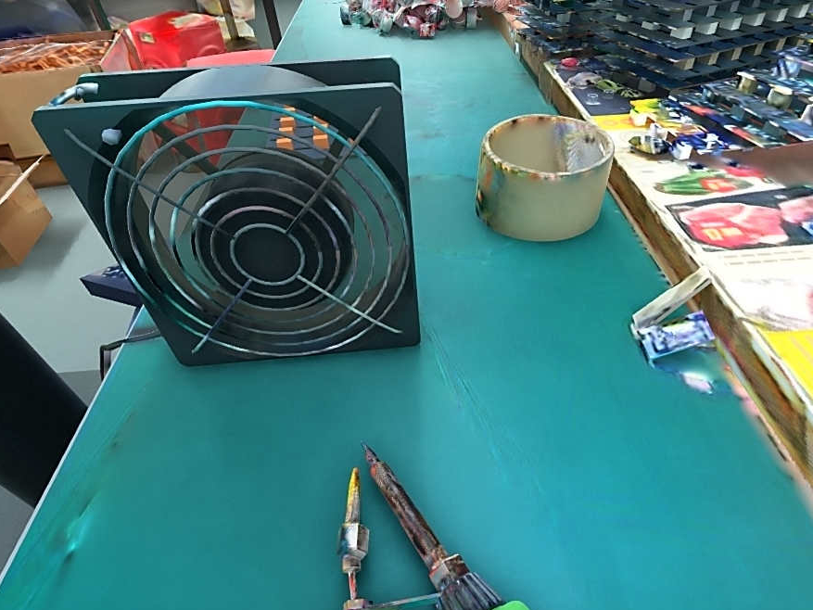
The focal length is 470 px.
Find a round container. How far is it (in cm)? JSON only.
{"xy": [553, 164], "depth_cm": 34.0}
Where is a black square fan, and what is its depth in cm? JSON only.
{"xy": [294, 248], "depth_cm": 19.5}
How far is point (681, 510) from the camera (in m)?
0.178
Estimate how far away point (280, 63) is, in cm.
17.5
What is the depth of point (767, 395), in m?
0.201
